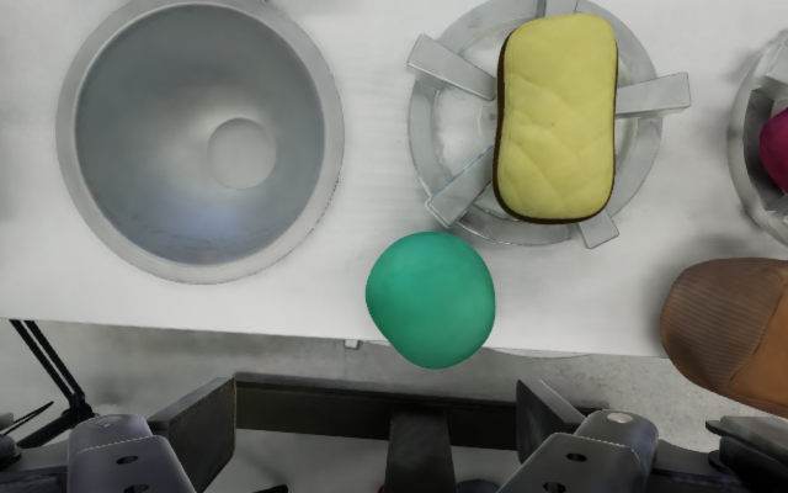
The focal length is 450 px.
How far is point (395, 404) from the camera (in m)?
0.676
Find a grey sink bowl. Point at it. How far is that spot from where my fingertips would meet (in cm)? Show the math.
Where the fingertips would meet: pixel (380, 404), depth ~ 13.6 cm
Grey sink bowl: pixel (243, 105), depth ~ 31.0 cm
Ahead = object depth - fingertip depth = 31.0 - 13.6 = 17.4 cm
Right of the fingertips ~ -10.0 cm
Down from the fingertips ~ -14.4 cm
Total distance = sqrt(ahead**2 + right**2 + down**2) = sqrt(17.4**2 + (-10.0)**2 + (-14.4)**2) = 24.7 cm
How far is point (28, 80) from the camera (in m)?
0.258
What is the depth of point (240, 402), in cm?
69.1
